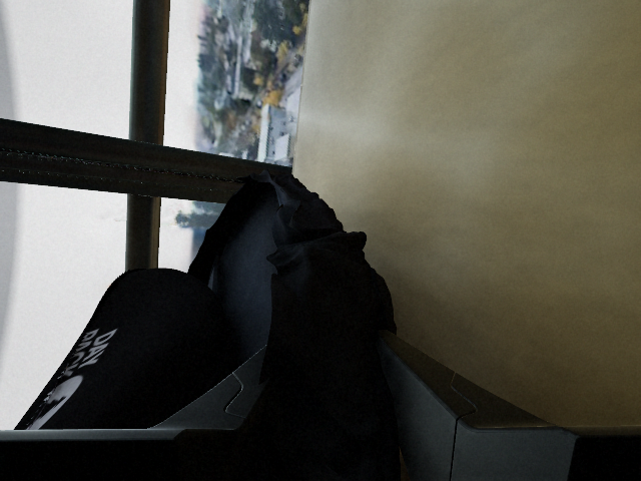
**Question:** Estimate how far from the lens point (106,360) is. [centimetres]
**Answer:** 15.7 cm

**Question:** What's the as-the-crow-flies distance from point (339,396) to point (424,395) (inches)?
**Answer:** 0.8 in

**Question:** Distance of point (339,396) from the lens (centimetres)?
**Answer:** 7.2 cm

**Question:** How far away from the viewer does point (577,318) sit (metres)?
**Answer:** 0.097 m

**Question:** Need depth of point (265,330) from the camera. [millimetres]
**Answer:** 160 mm

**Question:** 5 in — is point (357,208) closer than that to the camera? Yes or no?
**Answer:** No

